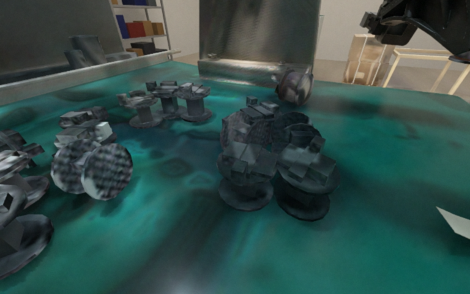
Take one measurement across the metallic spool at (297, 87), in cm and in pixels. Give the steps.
True size: about 3.7 cm
Opposite edges: (277, 83), (312, 91)
Apparent size = sqrt((312 - 277)^2 + (91 - 83)^2) = 36 px
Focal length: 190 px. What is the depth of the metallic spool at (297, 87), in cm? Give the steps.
Distance = focal length * true size / apparent size = 190 * 3.7 / 36 = 19.5 cm
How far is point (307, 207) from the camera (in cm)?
9.2
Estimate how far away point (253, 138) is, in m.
0.111
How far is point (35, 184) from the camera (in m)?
0.106
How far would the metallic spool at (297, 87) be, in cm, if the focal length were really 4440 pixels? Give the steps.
Distance = focal length * true size / apparent size = 4440 * 3.7 / 36 = 456.3 cm
